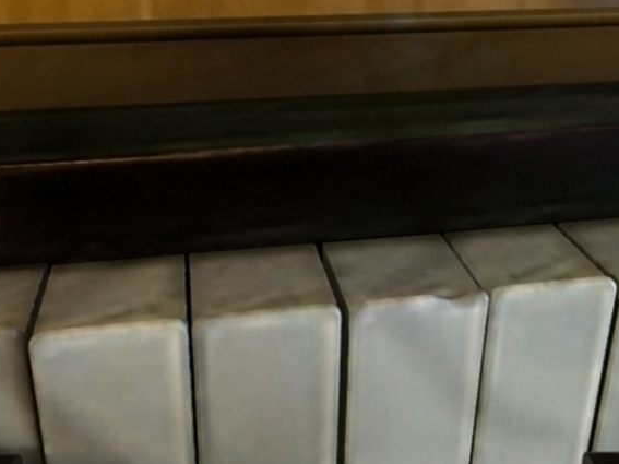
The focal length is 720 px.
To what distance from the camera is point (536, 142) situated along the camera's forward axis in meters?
0.131

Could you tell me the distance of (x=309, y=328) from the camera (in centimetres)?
11.5

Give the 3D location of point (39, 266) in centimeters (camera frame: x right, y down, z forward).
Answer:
(-4.6, 0.6, 12.7)

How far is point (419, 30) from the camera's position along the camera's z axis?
17.2cm

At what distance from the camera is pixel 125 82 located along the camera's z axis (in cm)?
13.0

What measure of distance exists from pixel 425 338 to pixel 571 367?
1.13 inches

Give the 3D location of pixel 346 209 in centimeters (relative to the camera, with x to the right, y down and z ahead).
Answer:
(0.7, -0.4, 13.0)

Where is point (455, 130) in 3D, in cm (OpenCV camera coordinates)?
(2.6, -1.8, 12.8)

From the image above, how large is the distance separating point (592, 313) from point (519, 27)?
8.2 cm

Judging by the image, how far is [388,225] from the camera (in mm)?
133

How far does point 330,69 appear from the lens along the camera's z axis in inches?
5.48

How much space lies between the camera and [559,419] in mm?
134

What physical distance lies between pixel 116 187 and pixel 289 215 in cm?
3.0

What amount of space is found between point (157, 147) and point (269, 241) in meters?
0.026

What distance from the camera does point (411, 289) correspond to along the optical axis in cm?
12.2

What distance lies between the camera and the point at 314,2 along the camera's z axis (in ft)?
2.721
